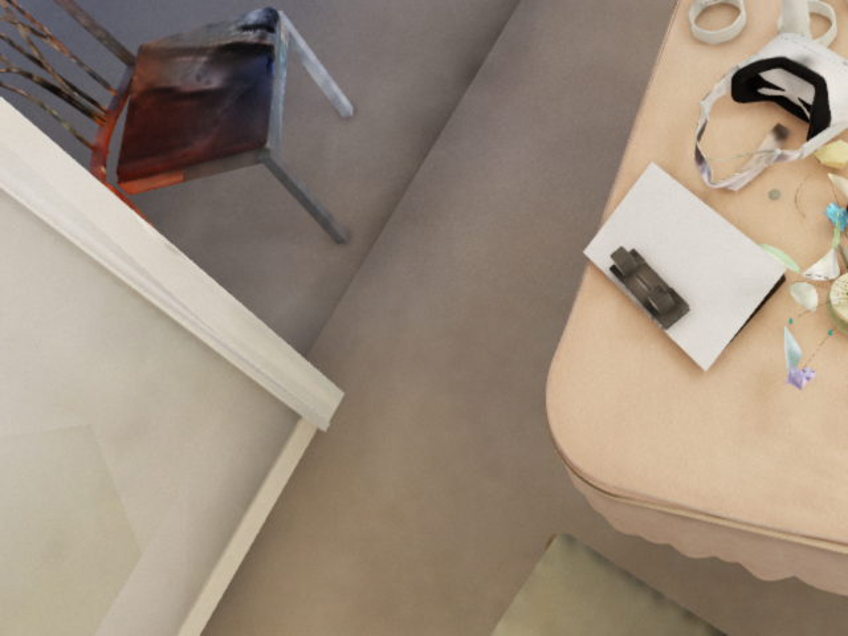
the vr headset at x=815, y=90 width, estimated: 0.26 metres.
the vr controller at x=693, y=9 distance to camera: 1.81 metres.
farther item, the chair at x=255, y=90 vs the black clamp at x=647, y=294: The chair.
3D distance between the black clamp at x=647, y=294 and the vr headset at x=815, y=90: 0.39 metres.
